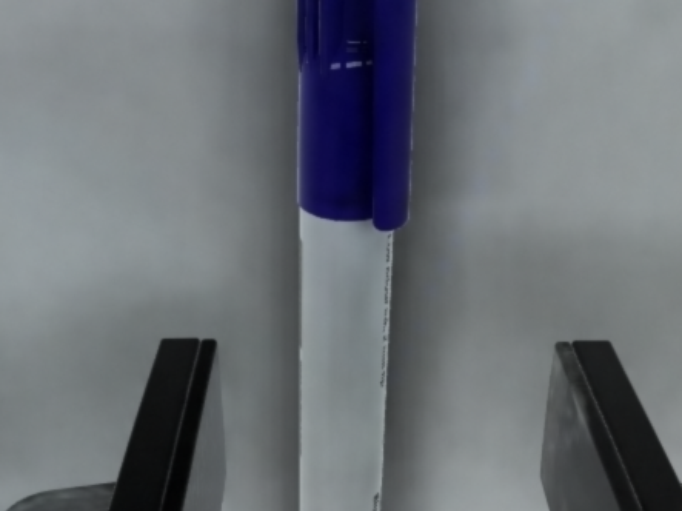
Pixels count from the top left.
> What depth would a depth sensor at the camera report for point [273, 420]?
19.1 cm
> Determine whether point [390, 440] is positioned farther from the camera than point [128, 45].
yep
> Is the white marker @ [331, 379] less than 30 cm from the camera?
yep
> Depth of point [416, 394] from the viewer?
18.8 cm
